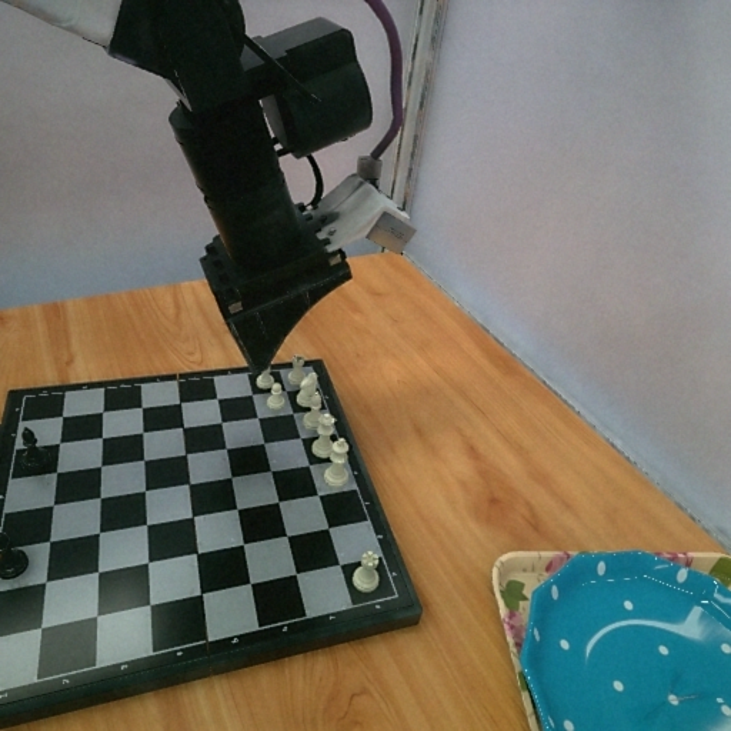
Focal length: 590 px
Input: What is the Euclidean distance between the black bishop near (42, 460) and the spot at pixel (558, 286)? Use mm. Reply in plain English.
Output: Straight line: 526 mm.
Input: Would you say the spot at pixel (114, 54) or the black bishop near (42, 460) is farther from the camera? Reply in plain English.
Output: The black bishop near (42, 460) is farther.
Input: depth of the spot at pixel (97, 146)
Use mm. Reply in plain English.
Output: 651 mm, roughly.
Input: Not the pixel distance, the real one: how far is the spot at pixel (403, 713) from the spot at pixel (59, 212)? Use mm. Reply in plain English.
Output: roughly 617 mm
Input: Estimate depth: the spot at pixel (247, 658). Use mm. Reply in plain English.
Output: Approximately 371 mm.
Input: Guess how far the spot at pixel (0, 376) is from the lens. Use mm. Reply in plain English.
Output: Roughly 556 mm.
